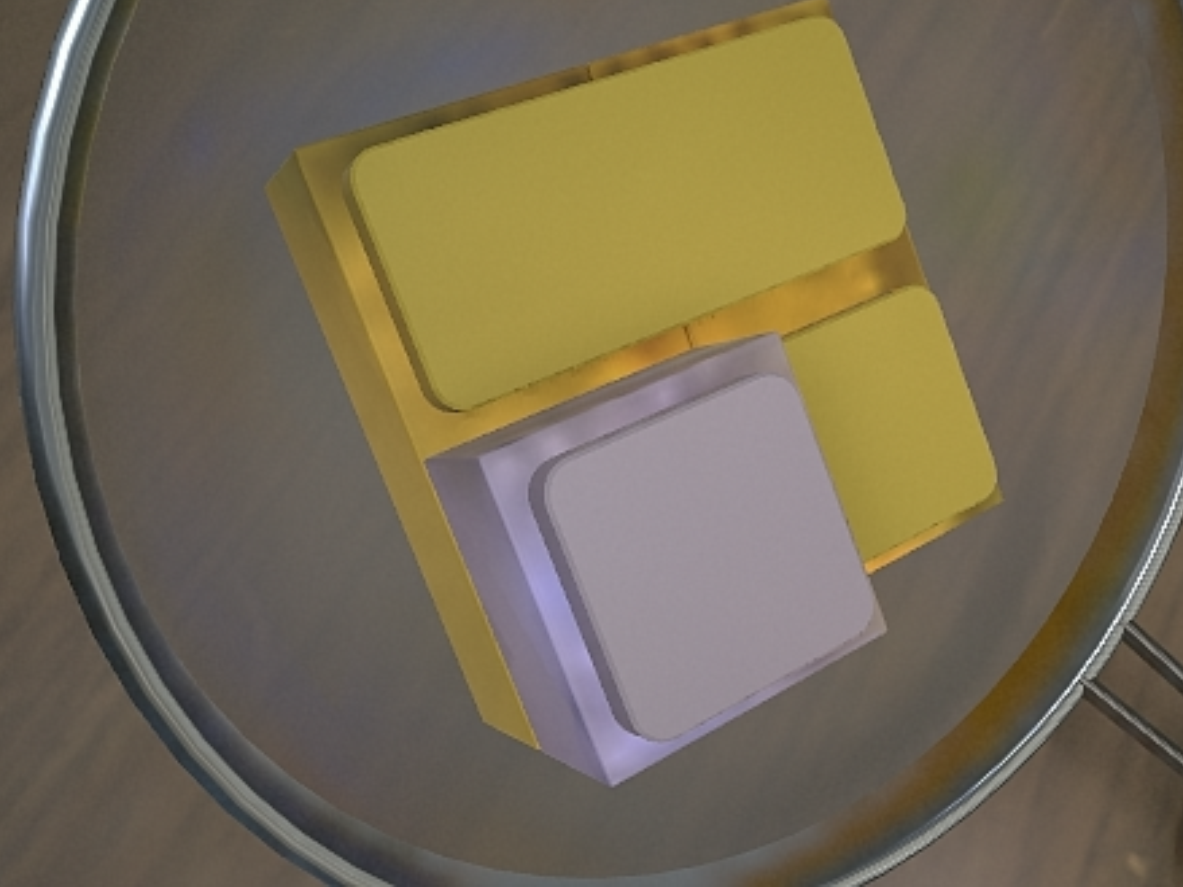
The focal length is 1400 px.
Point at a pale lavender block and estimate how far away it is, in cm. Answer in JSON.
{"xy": [626, 648], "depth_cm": 12.0}
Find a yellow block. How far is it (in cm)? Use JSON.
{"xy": [631, 211], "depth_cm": 14.4}
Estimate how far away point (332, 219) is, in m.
0.134
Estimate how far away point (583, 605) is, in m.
0.119
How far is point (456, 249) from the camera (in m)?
0.135
